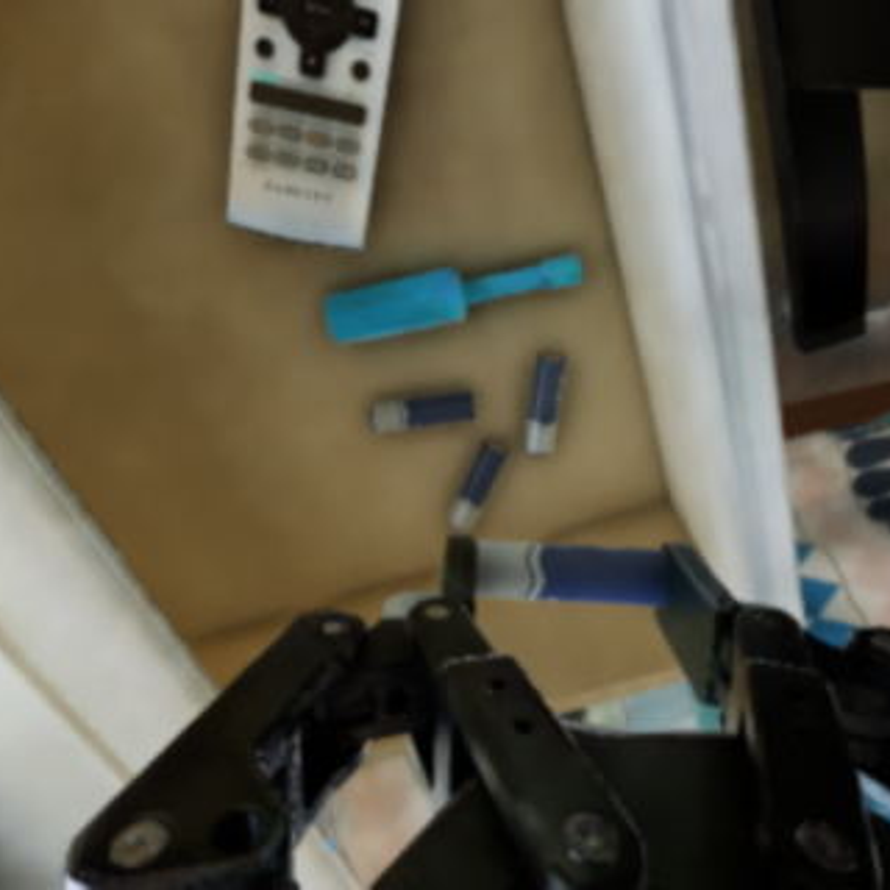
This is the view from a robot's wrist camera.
* **side offset from the fingertips to the silver remote control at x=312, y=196:** Left by 80 mm
* **the silver remote control vertical offset from gripper line, end-effector frame:** Up by 100 mm
